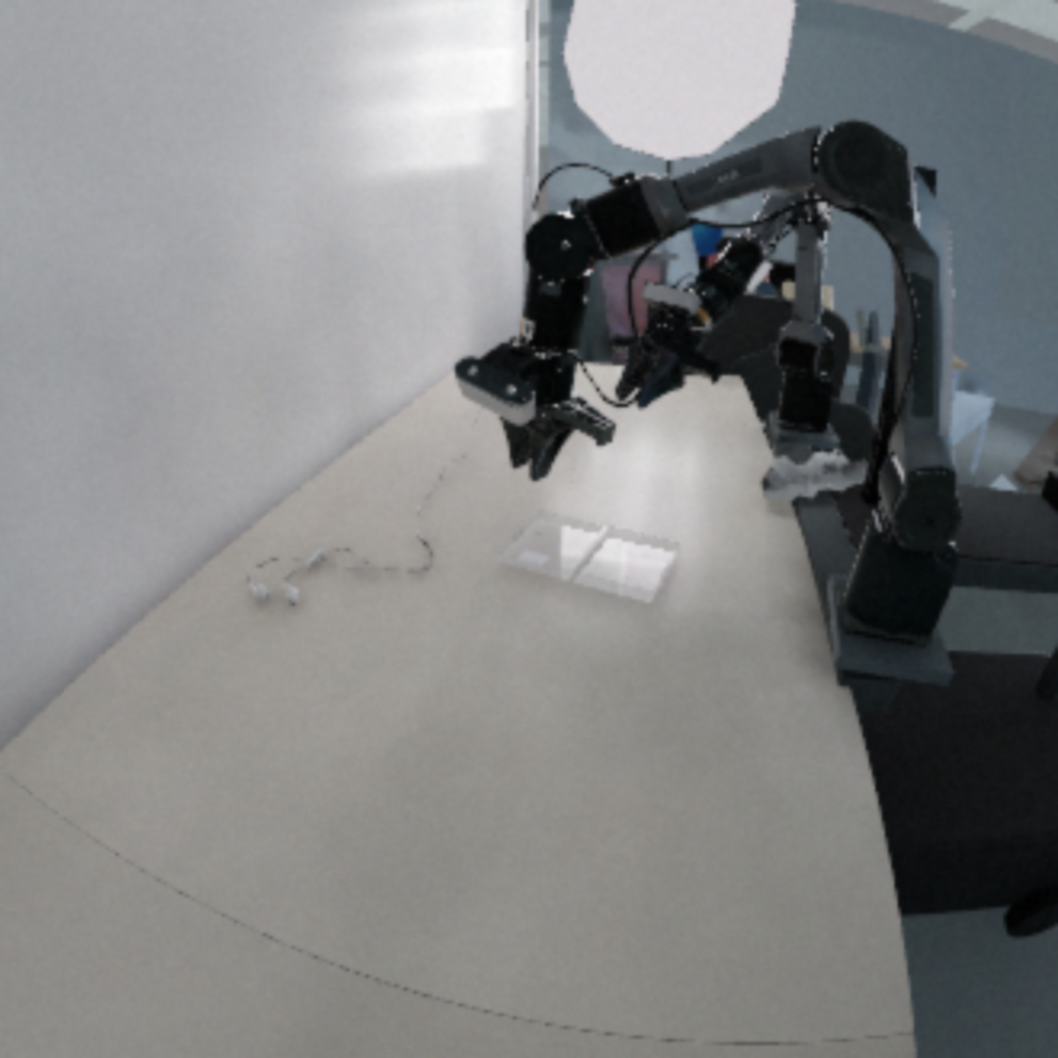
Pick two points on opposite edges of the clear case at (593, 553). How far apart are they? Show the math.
Physical span ≈ 18.8 cm
Opposite edges: (513, 534), (666, 572)
Span in the image = √((666 - 513)² + (572 - 534)²) = 158 px
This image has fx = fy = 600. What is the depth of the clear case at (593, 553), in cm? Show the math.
Distance from the camera = focal length · physical span / span in the image = 600 · 18.8 / 158 = 71.4 cm
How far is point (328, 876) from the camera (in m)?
0.31
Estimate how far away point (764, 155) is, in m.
0.39
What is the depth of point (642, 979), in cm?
25.6
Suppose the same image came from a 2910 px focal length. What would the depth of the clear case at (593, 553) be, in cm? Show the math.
Distance from the camera = focal length · physical span / span in the image = 2910 · 18.8 / 158 = 346.3 cm
